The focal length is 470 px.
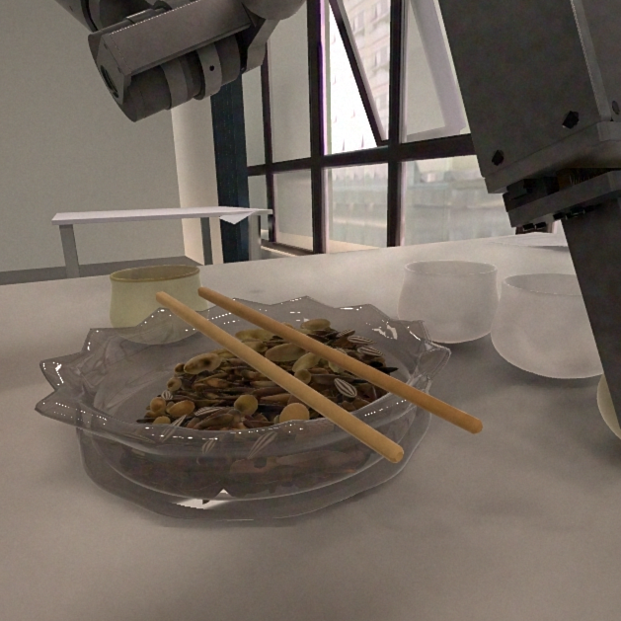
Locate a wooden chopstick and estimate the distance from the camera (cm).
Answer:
(301, 389), 16.5 cm

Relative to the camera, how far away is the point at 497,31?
0.16 meters

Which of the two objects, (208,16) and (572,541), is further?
(208,16)

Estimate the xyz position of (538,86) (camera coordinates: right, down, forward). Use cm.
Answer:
(7.3, -7.2, 15.0)

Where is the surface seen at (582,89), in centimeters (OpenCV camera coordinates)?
(8.1, -6.6, 13.9)

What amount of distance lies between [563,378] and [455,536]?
0.548ft

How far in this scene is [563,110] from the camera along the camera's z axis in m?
0.14

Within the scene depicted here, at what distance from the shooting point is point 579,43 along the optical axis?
13.8 centimetres

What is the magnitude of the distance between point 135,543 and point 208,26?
16.24 inches

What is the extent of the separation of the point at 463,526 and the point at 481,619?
0.04 m

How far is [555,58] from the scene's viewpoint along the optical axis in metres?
0.14

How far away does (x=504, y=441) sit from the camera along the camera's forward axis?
0.22 metres

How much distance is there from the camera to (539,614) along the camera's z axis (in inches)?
5.07

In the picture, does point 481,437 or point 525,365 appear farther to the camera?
point 525,365

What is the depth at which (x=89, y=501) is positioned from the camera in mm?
183

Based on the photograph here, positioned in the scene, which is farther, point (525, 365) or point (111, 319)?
point (111, 319)

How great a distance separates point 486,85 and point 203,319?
0.17 metres

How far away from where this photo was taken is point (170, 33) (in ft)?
1.30
